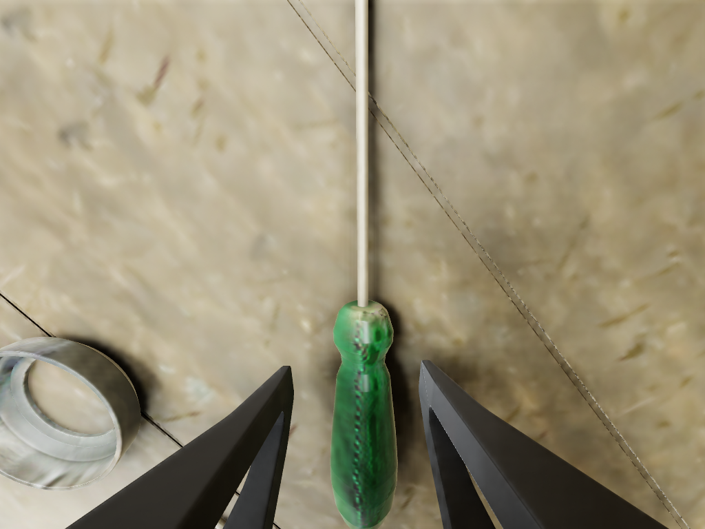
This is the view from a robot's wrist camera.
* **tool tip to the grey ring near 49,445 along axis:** 0.5 cm
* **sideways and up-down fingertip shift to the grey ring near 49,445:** Left: 13.2 cm and down: 4.4 cm
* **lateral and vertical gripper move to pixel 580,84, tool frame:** Right: 6.9 cm and up: 9.3 cm
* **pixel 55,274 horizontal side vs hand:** Left
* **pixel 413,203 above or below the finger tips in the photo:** Above
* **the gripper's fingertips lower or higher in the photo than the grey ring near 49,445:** Higher
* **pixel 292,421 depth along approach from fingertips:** 1.1 cm
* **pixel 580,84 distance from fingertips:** 11.9 cm
